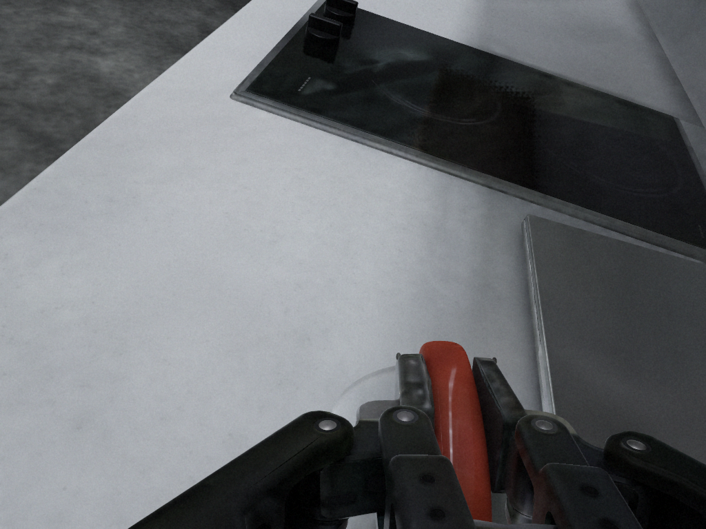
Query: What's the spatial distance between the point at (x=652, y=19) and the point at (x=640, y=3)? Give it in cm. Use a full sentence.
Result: A string stretched from the point at (x=652, y=19) to the point at (x=640, y=3) would measure 11.1 centimetres.
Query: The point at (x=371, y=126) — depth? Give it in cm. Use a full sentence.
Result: The depth of the point at (x=371, y=126) is 48.5 centimetres.
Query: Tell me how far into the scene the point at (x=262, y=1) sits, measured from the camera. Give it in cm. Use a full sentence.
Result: The picture puts the point at (x=262, y=1) at a depth of 64.2 centimetres.
